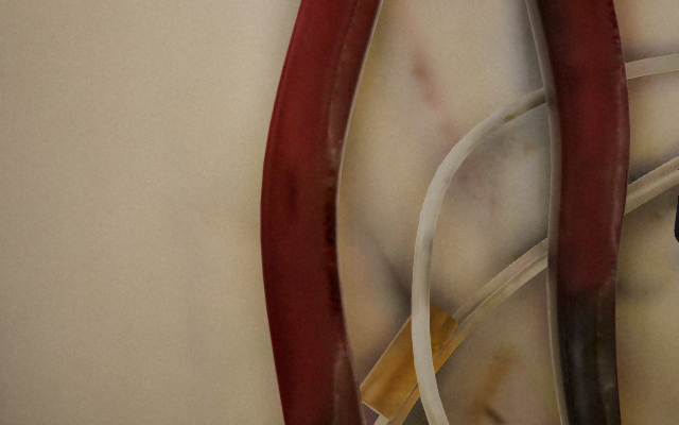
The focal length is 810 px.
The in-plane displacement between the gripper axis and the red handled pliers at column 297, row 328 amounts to 0.2 in left and 1.4 in down.
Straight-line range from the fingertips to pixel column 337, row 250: 1.8 in.
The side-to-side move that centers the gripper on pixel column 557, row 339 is 1.6 in right.
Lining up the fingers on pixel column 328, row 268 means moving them 0.0 in right and 1.1 in down.
